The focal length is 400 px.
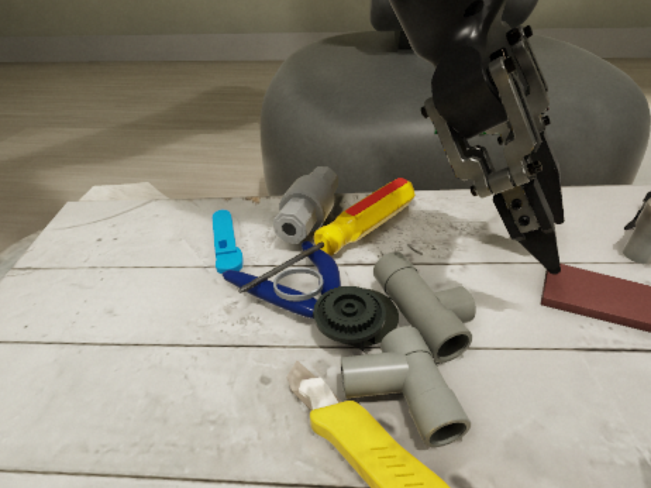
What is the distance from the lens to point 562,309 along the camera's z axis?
248 millimetres

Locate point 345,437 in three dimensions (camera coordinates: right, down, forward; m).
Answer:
(0.009, 0.087, 0.173)

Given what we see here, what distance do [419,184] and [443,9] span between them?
0.283 m

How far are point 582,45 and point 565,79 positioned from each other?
1.418 metres

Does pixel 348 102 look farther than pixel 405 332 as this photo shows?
Yes

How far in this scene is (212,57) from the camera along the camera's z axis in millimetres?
1791

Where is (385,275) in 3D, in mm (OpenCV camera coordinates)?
(38, 21, 252)

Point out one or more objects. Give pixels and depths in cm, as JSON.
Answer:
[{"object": "dark red block", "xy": [619, 298], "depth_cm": 24.7}, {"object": "blue handled pliers", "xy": [257, 291], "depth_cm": 25.6}, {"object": "gray pvc tee fitting", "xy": [427, 408], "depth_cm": 17.5}]

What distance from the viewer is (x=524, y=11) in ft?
1.833

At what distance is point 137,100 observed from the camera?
1370mm

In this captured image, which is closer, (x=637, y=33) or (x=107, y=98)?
(x=107, y=98)

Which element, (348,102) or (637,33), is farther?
(637,33)

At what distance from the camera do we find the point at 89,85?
5.058 ft

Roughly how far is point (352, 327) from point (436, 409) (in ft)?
0.207

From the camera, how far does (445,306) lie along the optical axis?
0.738 ft

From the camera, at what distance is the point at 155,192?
804mm

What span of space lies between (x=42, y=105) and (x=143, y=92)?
1.037 ft

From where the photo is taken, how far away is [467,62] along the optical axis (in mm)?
183
